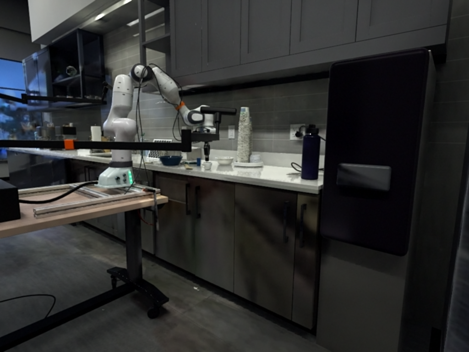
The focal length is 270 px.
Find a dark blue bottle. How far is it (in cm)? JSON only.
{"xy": [309, 158], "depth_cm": 140.1}
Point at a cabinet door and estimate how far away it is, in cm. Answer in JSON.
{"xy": [272, 272], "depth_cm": 147.9}
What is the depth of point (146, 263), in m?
2.284
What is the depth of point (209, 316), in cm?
161.6
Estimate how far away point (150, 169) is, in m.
2.139
